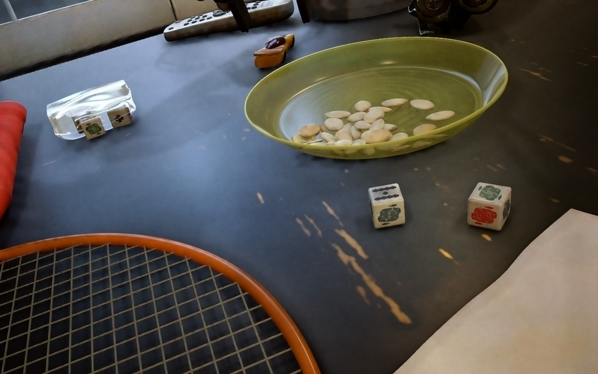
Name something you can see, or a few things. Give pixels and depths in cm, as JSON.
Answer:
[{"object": "small white die", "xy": [494, 199], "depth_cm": 23.9}, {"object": "remote control", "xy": [227, 20], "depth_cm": 61.6}, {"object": "small toy car", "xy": [272, 51], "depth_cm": 48.6}, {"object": "small clear bag", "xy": [80, 111], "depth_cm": 43.6}]

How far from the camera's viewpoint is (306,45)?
0.534m

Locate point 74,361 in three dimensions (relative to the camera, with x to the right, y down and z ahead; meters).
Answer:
(-0.094, 0.073, 0.215)

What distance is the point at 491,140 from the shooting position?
315mm

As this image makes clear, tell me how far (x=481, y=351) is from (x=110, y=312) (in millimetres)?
170

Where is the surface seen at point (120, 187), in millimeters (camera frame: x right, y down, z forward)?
(-123, 0, 351)

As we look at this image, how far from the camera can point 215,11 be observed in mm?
635

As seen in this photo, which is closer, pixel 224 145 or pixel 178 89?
pixel 224 145

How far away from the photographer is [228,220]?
29.5cm

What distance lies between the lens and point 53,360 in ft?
0.751

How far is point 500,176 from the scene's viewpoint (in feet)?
0.925

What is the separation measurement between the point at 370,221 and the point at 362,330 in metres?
0.072

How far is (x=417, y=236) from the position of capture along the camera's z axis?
25.3 centimetres

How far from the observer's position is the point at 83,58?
65.7 centimetres

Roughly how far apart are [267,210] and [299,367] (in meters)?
0.112

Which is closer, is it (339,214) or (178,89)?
(339,214)

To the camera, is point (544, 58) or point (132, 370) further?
point (544, 58)

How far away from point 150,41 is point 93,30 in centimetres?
171.2
